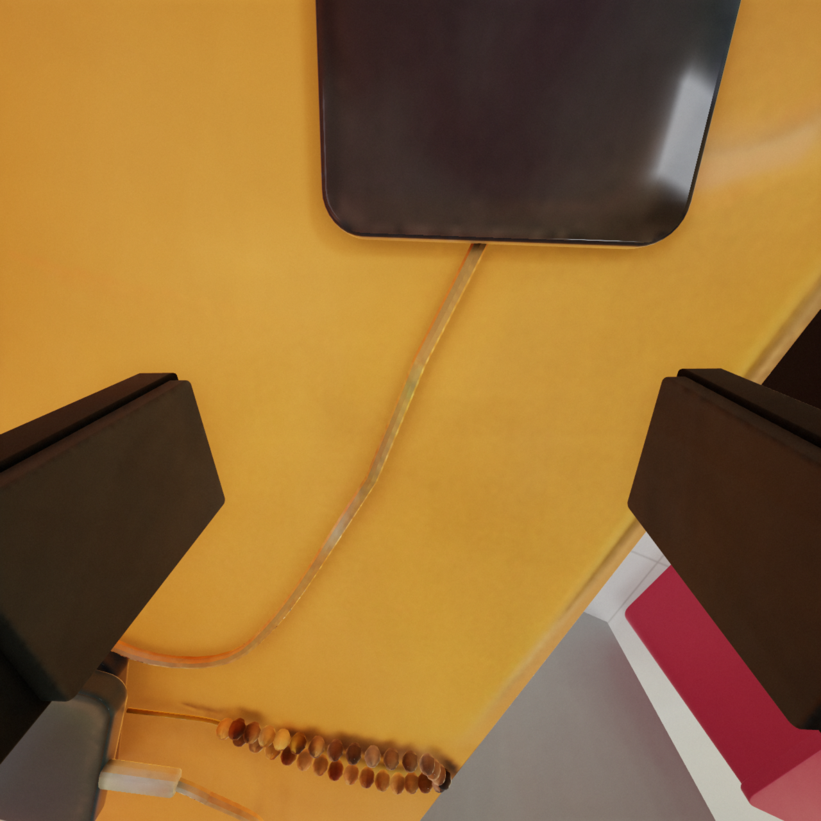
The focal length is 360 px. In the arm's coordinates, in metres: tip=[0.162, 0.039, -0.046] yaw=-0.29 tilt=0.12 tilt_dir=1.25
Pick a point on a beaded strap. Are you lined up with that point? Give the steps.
Beaded strap: pixel (435, 780)
Going straight down, the gripper lands at: (422, 393)
Gap right in the picture ≈ 0.004 m
Gap up in the picture ≈ -0.160 m
Picture right, in the arm's axes = (cos(yaw), sin(yaw)) = (cos(-0.29), sin(-0.29)) = (0.958, -0.286)
Picture up, in the arm's axes = (-sin(yaw), cos(yaw)) = (0.286, 0.958)
Move = gap right * picture right + gap up * picture up = 0.004 * (0.958, -0.286) + (-0.160) * (0.286, 0.958) = (-0.042, -0.154) m
New position = tip + move = (0.162, 0.039) + (-0.042, -0.154) = (0.120, -0.115) m
Distance to move = sqrt((-0.042)^2 + (-0.154)^2) = 0.160 m
Lined up (within 0.02 m)? 0.160 >= 0.02, so no
